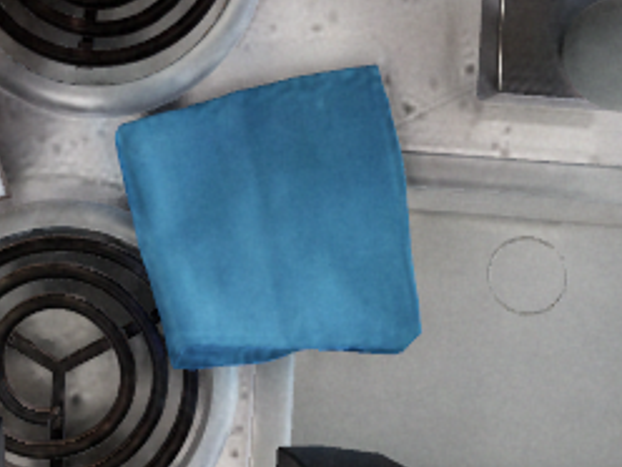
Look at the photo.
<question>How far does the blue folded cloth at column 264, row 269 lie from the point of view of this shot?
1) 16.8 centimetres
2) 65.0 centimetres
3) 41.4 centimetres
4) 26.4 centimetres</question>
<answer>4</answer>
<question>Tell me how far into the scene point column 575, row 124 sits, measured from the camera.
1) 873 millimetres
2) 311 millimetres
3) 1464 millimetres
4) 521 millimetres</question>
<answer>2</answer>
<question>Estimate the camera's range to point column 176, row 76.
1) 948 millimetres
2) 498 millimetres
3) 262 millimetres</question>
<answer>3</answer>
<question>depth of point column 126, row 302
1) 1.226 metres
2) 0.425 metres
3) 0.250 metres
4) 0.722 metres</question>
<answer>3</answer>
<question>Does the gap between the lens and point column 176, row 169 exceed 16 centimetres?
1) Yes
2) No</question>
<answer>1</answer>
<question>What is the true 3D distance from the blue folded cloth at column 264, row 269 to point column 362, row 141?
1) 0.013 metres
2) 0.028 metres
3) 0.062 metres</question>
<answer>3</answer>
